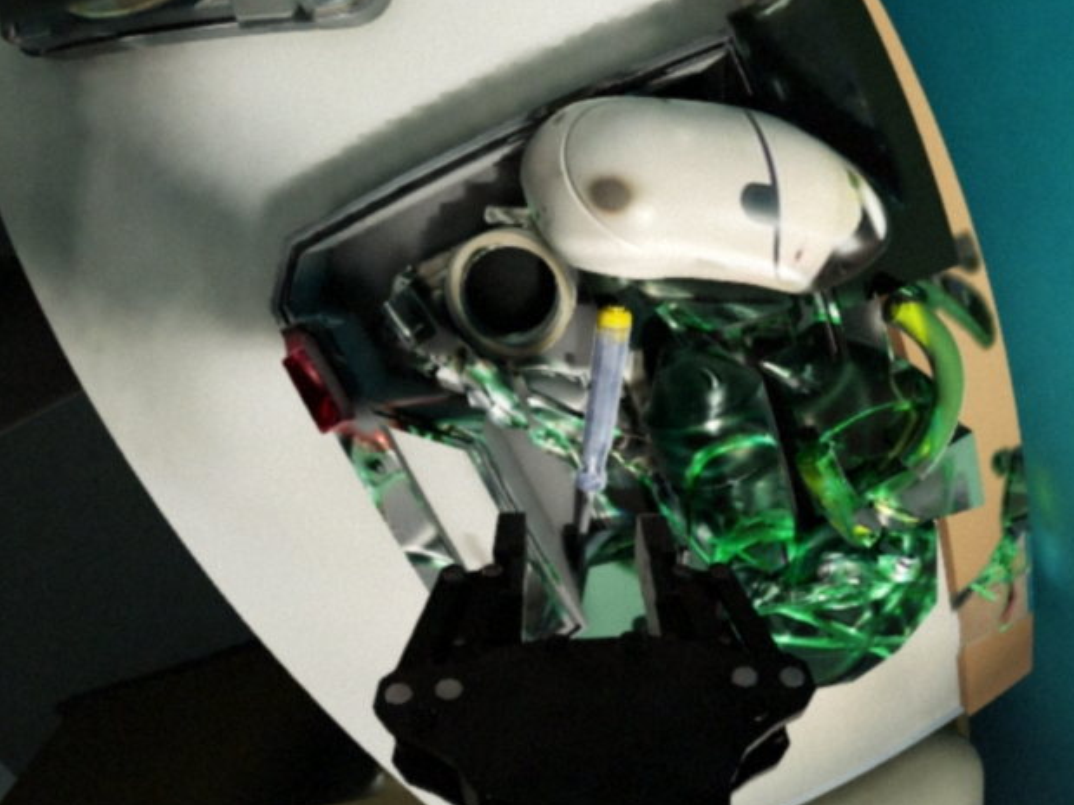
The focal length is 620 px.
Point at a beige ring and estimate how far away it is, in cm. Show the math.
Location: (493, 349)
Endpoints: (462, 246), (553, 343)
Apparent span = sqrt((553 - 462)^2 + (343 - 246)^2) = 133 px
Real span: about 5.0 cm
Distance = focal length * real span / apparent span = 620 * 5.0 / 133 = 23.3 cm
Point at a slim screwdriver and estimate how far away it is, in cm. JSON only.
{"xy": [589, 471], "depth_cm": 25.7}
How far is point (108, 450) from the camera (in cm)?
109.5
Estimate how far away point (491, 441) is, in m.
0.243
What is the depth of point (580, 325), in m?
0.260
